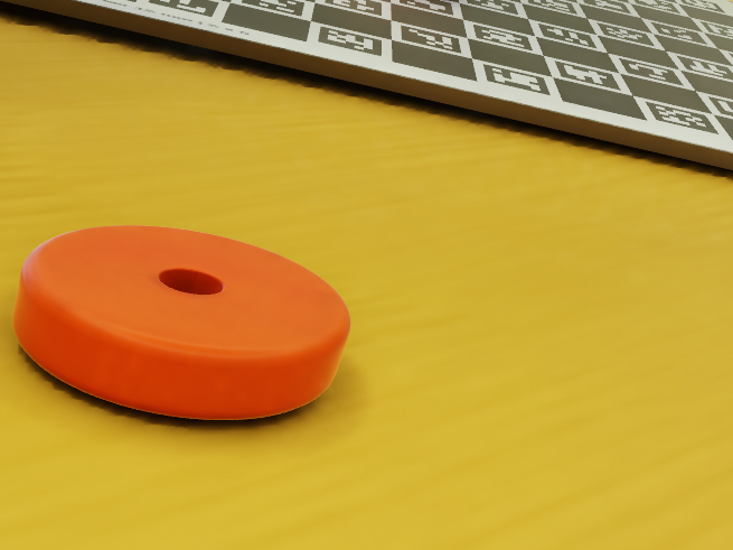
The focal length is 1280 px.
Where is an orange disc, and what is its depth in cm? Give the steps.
Position in the image: (119, 308)
Edges: (17, 293), (343, 352)
Span in the image = sqrt((343 - 17)^2 + (352 - 293)^2) = 331 px
Real span: about 3.5 cm
Depth = focal length * real span / span in the image = 1280 * 3.5 / 331 = 13.5 cm
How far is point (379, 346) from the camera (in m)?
0.16
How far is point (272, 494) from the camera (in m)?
0.12
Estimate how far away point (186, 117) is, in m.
0.24
